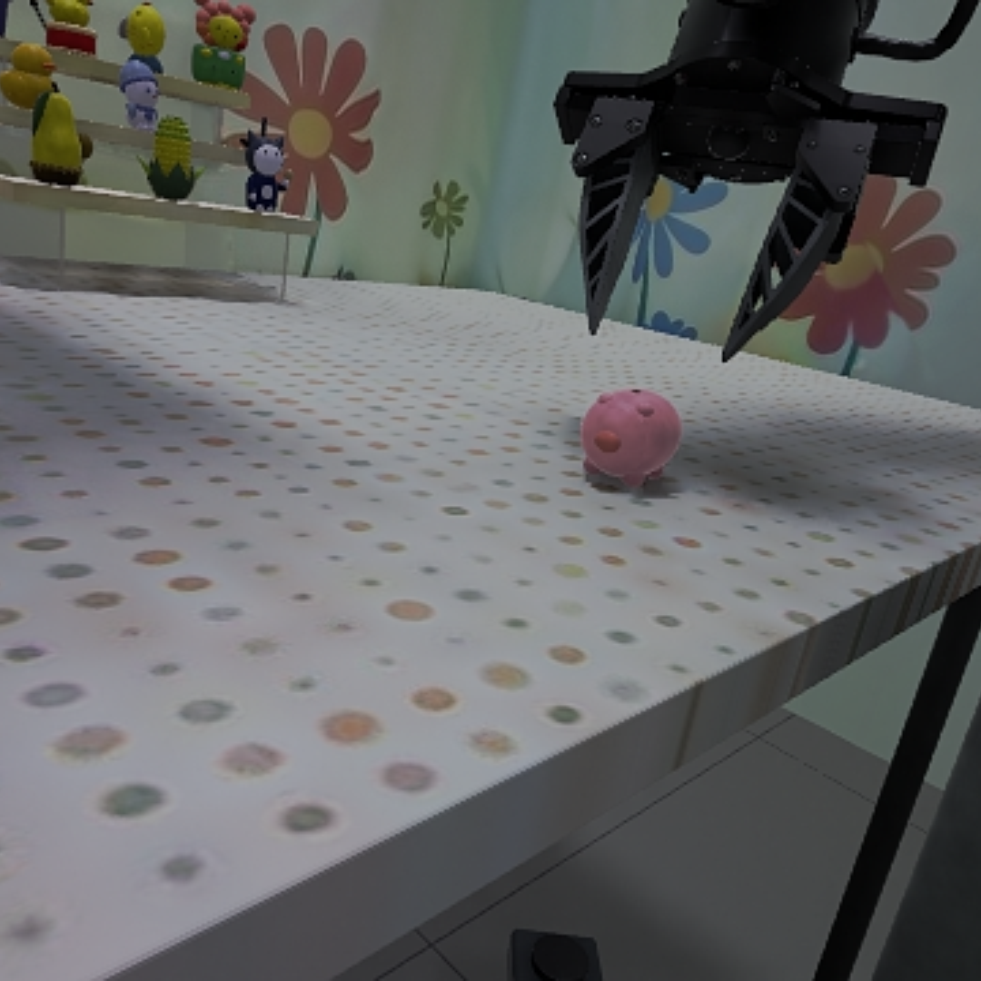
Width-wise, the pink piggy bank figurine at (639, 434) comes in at 3.4 cm.
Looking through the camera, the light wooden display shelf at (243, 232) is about 65.1 cm away.
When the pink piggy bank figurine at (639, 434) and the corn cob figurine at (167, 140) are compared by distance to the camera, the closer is the pink piggy bank figurine.
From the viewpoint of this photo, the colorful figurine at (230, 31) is 65.3 cm away.
